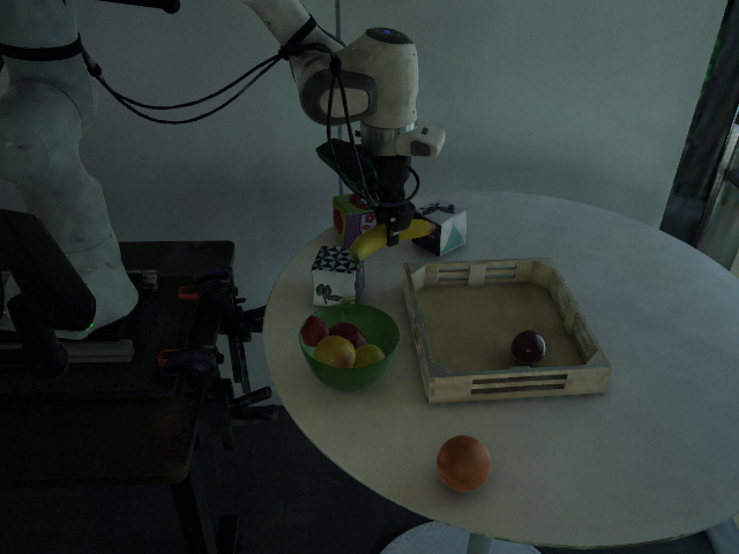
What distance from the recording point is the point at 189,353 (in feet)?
3.47

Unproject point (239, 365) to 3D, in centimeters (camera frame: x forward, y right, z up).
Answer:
(135.2, -25.9, -17.6)

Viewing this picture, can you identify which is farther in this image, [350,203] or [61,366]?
[350,203]

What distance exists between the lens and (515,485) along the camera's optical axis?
910mm

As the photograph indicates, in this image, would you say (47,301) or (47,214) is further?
(47,214)

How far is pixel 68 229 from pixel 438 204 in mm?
686

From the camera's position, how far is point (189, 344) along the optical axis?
1.16 m

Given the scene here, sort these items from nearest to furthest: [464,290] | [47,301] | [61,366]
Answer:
1. [47,301]
2. [61,366]
3. [464,290]

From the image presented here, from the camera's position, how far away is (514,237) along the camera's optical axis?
4.654ft

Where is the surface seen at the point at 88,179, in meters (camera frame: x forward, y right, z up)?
(0.993, -0.411, 0.143)

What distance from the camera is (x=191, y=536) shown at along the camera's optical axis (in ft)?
4.82

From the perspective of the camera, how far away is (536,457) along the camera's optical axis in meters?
0.95

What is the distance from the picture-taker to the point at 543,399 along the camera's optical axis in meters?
1.04

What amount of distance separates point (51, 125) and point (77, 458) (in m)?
0.46

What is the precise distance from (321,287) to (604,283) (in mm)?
543

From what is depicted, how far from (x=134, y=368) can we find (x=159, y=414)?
0.11m

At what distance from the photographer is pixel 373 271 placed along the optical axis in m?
1.31
